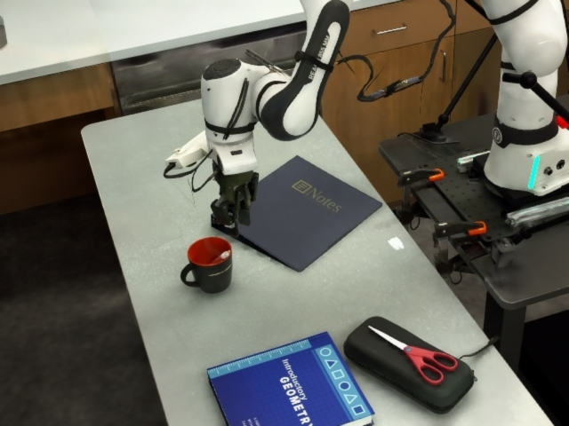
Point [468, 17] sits 2.72 meters from the camera.
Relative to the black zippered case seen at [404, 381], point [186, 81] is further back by 1.04 meters.
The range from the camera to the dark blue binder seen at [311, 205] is 1.96 meters.
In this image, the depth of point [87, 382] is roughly 2.62 meters.
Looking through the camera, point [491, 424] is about 1.47 meters away.
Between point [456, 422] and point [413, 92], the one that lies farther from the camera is point [413, 92].
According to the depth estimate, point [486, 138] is 2.05 meters from the camera.
